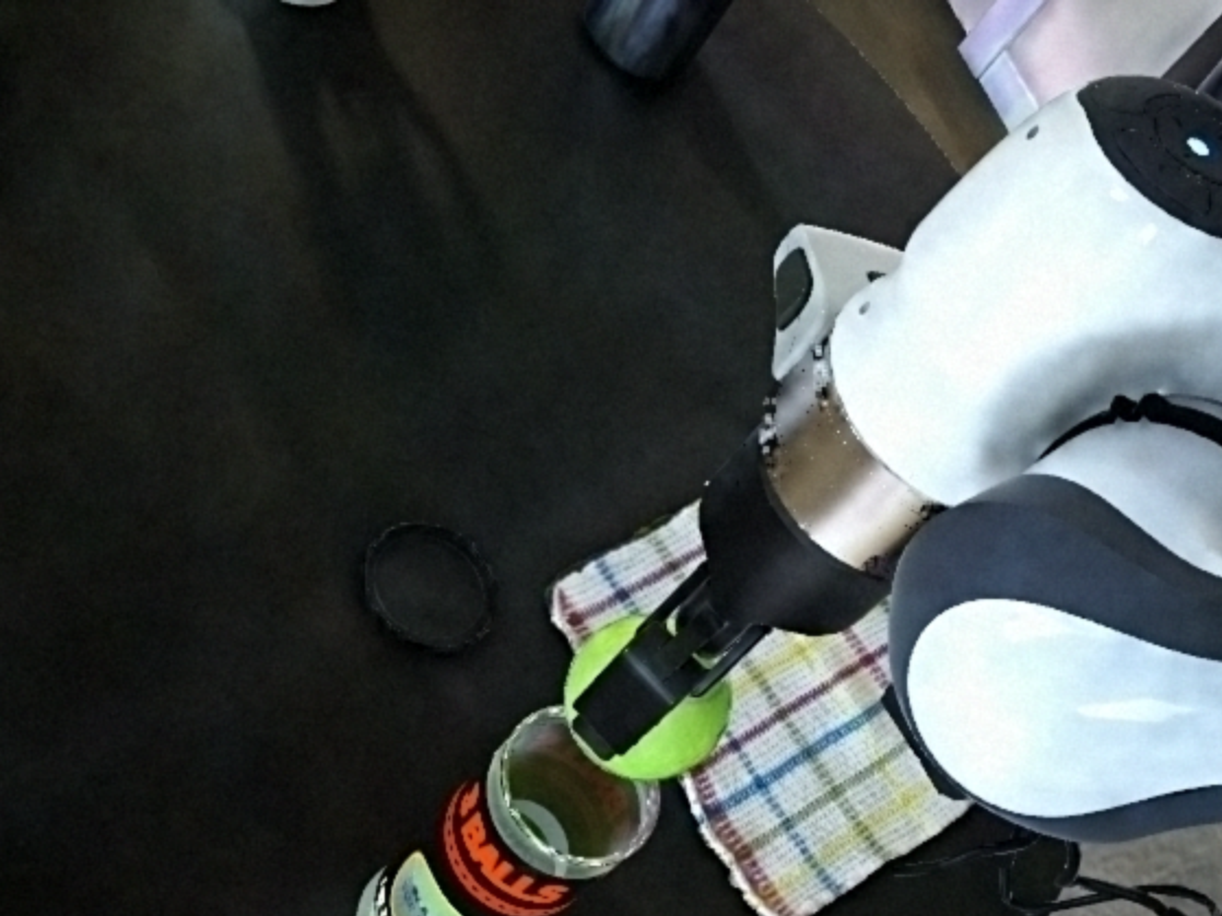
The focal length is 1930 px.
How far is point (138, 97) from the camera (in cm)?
115.9
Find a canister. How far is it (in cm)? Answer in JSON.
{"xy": [479, 860], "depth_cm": 84.8}
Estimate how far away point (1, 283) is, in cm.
105.7
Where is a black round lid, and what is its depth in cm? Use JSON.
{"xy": [440, 597], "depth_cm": 110.5}
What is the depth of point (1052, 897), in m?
1.235
